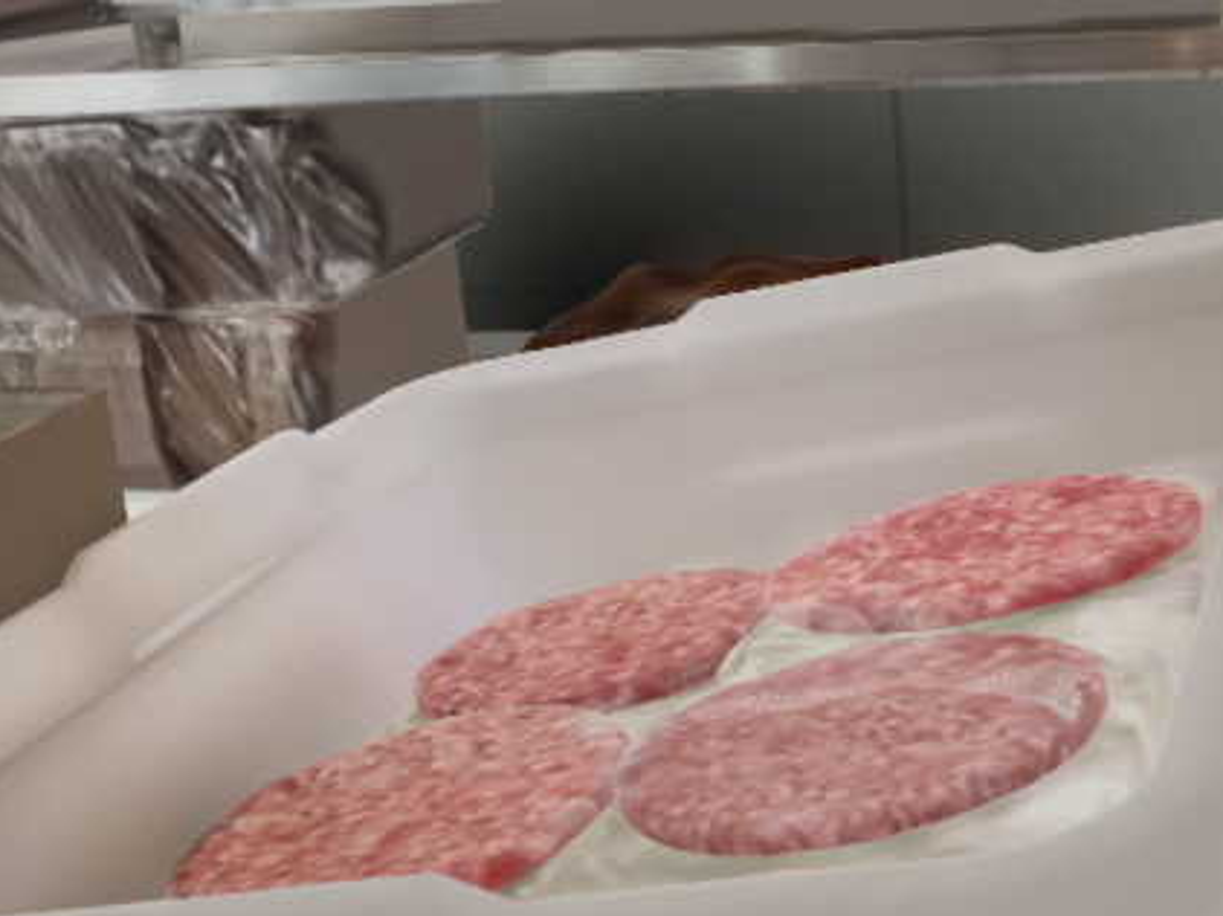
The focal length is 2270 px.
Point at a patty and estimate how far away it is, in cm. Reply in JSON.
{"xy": [940, 702], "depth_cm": 64.5}
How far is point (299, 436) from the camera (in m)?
0.83
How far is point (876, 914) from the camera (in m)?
0.35
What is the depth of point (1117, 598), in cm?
71.9
